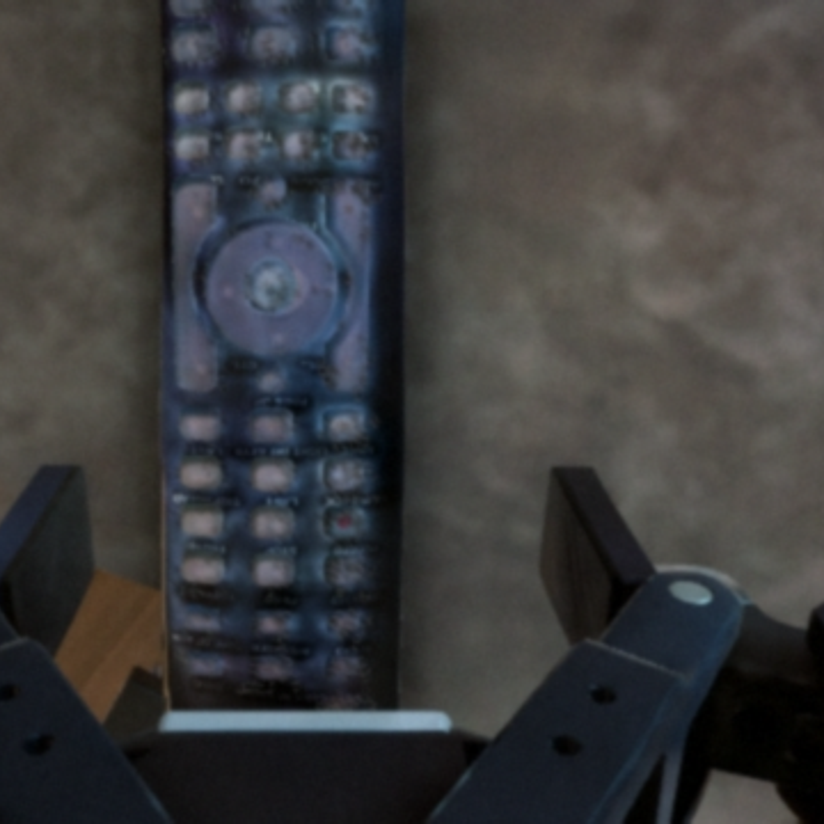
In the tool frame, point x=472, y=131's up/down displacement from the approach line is 58 mm up.
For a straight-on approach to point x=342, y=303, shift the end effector 4 mm to the right and 30 mm up.
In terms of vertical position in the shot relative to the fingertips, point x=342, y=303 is further up.
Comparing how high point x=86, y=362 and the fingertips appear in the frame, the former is higher.
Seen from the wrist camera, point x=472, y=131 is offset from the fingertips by 32 mm to the right.
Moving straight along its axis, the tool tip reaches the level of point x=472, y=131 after 54 mm.
